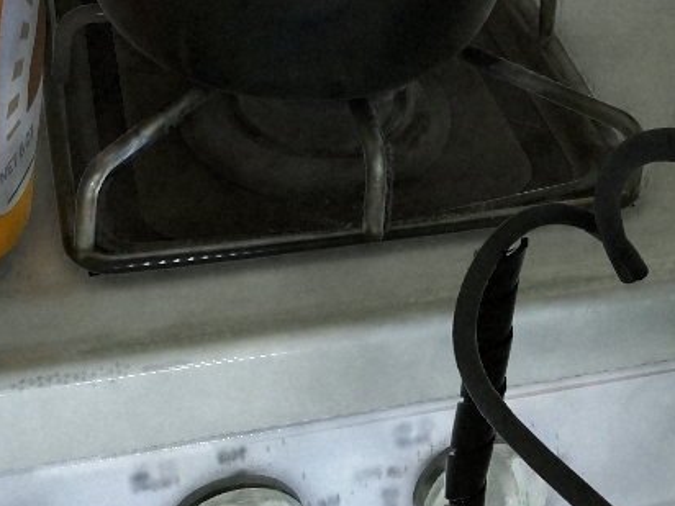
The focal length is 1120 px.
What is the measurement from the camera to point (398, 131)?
0.466 metres

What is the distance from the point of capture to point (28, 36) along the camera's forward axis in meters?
0.347

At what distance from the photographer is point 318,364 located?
362 millimetres

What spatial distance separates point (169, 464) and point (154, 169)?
0.133 metres

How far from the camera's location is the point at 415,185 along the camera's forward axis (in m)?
0.455

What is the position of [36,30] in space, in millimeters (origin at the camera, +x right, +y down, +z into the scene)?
(-95, -70, 356)

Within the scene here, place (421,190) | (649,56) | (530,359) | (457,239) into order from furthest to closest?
(649,56), (421,190), (457,239), (530,359)

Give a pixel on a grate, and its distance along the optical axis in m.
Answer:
(56, 58), 0.442 m

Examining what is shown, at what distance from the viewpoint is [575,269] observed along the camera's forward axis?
1.318ft

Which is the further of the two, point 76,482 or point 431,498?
point 431,498

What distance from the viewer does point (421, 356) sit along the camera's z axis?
372mm

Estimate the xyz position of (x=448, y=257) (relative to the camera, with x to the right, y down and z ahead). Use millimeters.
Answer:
(40, 2, 404)

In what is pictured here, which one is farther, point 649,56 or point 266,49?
point 649,56

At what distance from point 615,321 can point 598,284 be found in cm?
1.5

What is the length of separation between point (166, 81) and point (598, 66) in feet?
0.629

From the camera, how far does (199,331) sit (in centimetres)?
36.2

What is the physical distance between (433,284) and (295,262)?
49 mm

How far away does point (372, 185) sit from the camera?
15.31 inches
